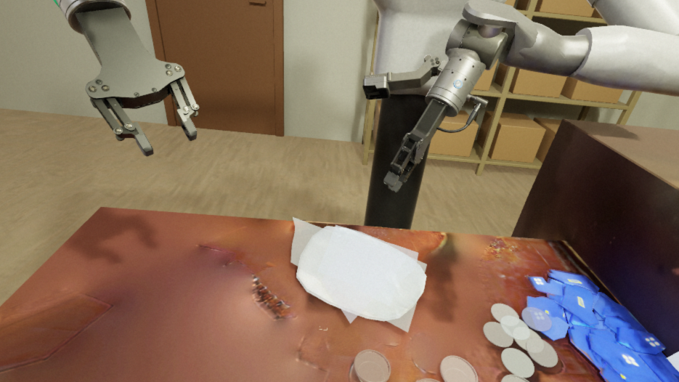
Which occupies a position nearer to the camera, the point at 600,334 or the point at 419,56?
the point at 600,334

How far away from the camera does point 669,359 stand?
0.405 metres

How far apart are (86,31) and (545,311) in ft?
2.093

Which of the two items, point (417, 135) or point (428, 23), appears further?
point (428, 23)

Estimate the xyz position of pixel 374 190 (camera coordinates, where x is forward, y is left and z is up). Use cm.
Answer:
(83.2, -9.0, 0.1)

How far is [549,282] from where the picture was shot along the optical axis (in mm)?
513

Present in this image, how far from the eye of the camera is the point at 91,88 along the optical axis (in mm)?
320

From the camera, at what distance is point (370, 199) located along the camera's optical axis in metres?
0.856

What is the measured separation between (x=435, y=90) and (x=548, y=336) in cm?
37.3

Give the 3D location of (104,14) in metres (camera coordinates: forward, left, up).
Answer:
(0.340, 0.234, 0.176)

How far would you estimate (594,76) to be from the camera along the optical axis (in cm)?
50.8

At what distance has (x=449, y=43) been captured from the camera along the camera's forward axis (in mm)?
520

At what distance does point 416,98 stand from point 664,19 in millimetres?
392

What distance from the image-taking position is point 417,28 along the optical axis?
604 mm

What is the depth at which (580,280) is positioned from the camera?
1.710 ft

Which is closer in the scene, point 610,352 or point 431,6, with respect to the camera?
point 610,352

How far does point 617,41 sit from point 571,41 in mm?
58
